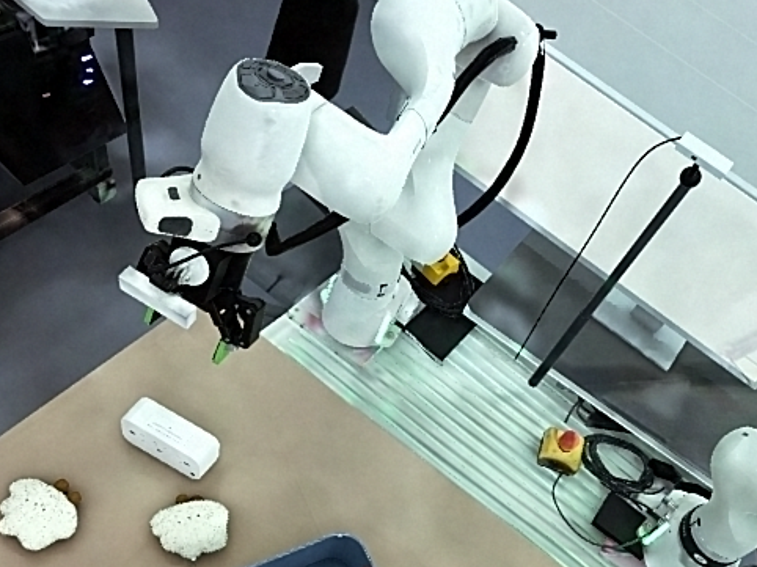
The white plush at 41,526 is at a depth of 93.1 centimetres.
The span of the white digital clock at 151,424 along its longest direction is 14.0 centimetres.
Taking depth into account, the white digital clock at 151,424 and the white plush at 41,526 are 18.9 centimetres apart.
